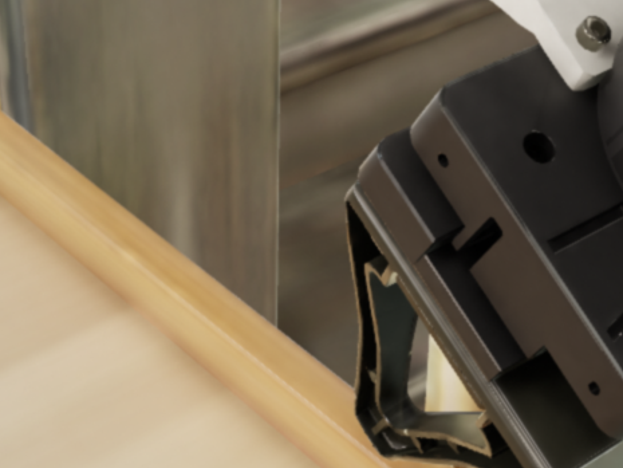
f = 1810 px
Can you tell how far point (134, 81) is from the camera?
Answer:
788 mm.
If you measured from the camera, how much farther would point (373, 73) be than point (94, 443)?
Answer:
1073 mm.
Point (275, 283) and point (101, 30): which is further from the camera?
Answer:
Point (275, 283).
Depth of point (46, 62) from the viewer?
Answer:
754 mm.
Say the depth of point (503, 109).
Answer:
294 mm.
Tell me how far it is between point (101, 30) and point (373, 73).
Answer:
750 mm.
